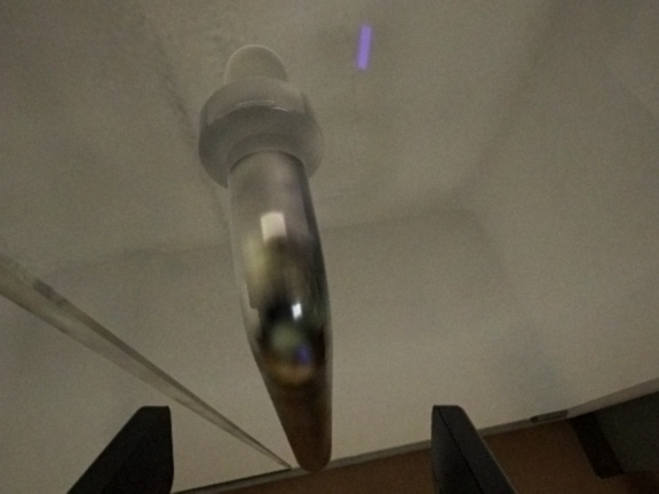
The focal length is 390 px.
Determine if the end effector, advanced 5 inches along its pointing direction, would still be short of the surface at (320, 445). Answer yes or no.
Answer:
No.
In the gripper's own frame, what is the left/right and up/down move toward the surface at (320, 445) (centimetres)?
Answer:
0.3 centimetres to the right / 4.4 centimetres down.
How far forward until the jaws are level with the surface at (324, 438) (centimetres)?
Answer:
5.5 centimetres.
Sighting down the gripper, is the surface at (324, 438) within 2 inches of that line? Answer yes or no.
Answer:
Yes.
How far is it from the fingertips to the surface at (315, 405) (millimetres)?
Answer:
16 millimetres.
